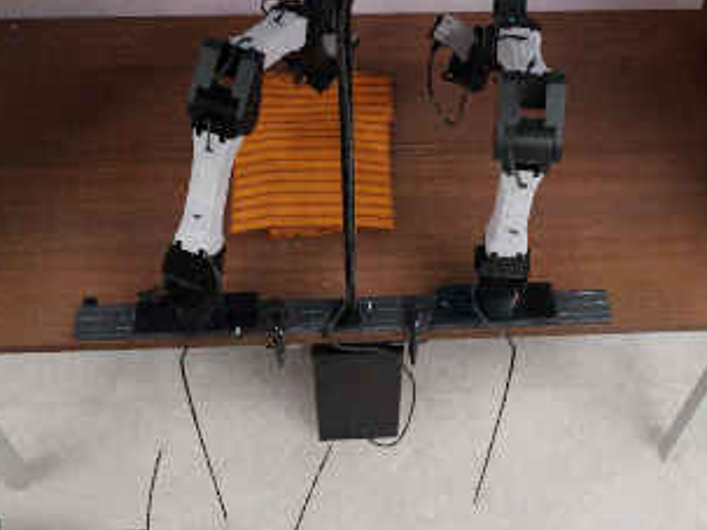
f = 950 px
> camera to the spot at (x=316, y=176) distance pls
[feet] Round it. Leave out the unit.
6
> Where along the depth axis is the spot at (x=10, y=360), counting from the camera? [feet] Round it. Leave out the unit.
8
> Report the point-to-point distance between the spot at (x=584, y=61) and the spot at (x=269, y=52). [feet] Round it. Leave out the unit.
3
> Which one is closer to the lens, the spot at (x=584, y=61) or the spot at (x=269, y=52), in this image?
spot at (x=269, y=52)
> Please estimate how far the spot at (x=124, y=470) lies from the spot at (x=316, y=176). [feet] Round it. Leave out the unit.
3
